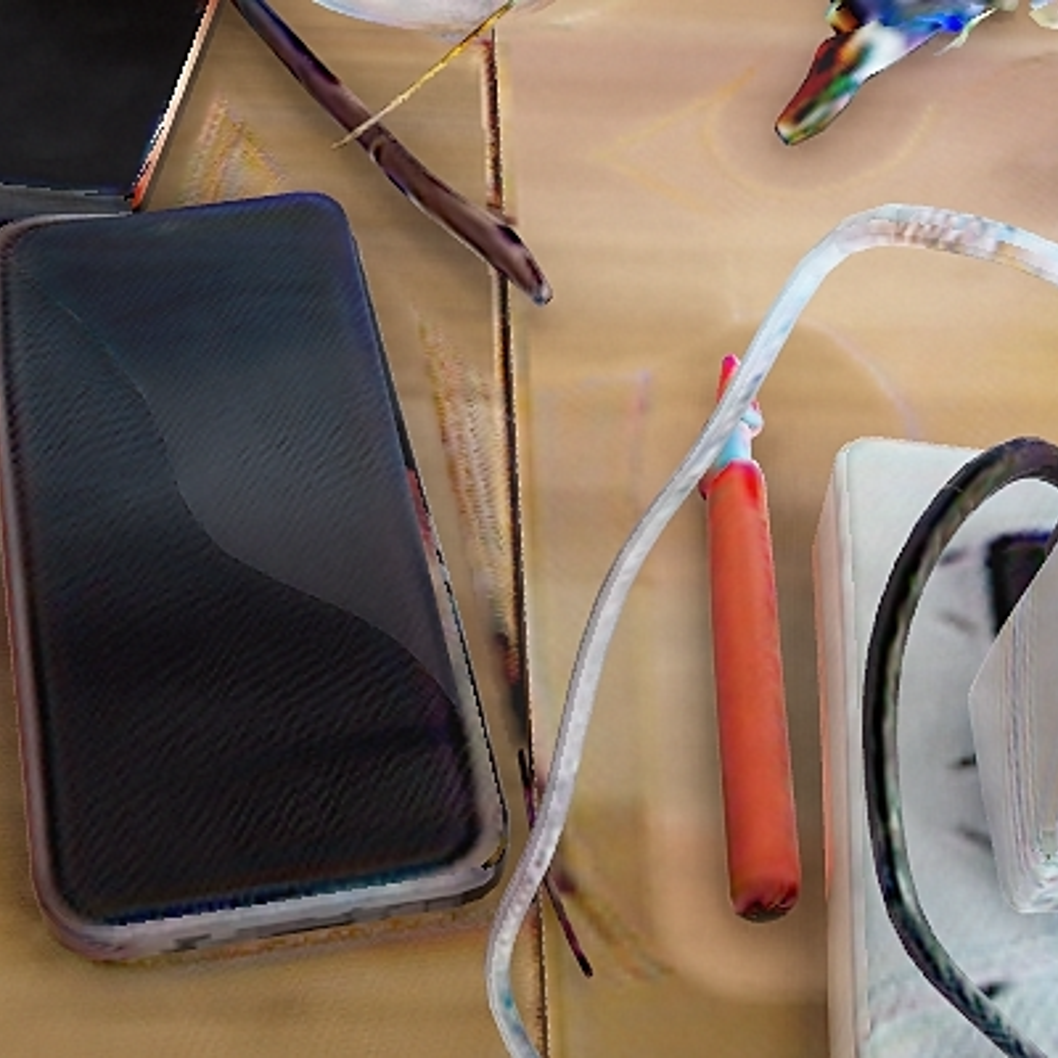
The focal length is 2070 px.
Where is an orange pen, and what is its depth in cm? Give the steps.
Pixel: (755, 702)
Endpoints: (714, 663), (779, 658)
Apparent size = √((779 − 714)² + (663 − 658)²) = 65 px
Real size ≈ 1.2 cm
Depth = focal length × real size ÷ apparent size = 2070 × 1.2 ÷ 65 = 38.2 cm
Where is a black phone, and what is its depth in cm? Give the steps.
Pixel: (234, 636)
Endpoints: (5, 598), (436, 536)
Apparent size = √((436 − 5)² + (598 − 536)²) = 435 px
Real size ≈ 7.9 cm
Depth = focal length × real size ÷ apparent size = 2070 × 7.9 ÷ 435 = 37.6 cm
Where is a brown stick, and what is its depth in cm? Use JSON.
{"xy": [488, 234], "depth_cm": 42.7}
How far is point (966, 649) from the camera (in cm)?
35.5
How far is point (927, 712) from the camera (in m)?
0.346
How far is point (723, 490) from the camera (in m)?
0.399
